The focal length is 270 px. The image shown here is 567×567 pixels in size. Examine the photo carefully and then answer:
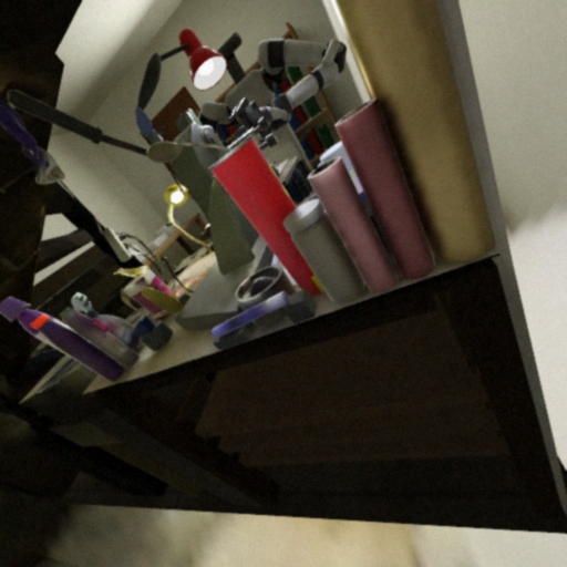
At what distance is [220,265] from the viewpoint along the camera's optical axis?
26.12 inches

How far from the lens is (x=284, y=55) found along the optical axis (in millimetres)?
1007

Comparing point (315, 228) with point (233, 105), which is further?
point (233, 105)

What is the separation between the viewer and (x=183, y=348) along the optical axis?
0.58 m

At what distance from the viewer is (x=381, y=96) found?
0.23 m

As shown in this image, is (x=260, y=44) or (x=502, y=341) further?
(x=260, y=44)

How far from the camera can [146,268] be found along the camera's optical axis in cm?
83.4

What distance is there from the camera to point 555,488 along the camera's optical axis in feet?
1.93

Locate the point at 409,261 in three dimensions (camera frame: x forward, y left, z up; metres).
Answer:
(0.312, -0.147, 0.025)

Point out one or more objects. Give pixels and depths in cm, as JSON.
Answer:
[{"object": "dusky pink roll", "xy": [330, 189], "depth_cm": 27.5}, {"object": "translucent spray bottle", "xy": [121, 354], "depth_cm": 64.7}, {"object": "tall gold tube", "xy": [444, 153], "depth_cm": 24.1}, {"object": "purple bottle", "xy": [65, 340], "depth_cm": 58.8}]

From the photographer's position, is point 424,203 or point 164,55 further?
point 164,55

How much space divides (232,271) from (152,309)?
339 millimetres

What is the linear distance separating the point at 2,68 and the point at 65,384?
2.975 feet

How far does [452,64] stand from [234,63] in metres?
1.25

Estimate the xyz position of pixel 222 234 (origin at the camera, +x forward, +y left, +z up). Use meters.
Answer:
(0.649, 0.150, 0.120)

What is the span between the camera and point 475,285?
321mm

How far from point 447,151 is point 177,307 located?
61.3 centimetres

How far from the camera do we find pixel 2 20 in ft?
2.66
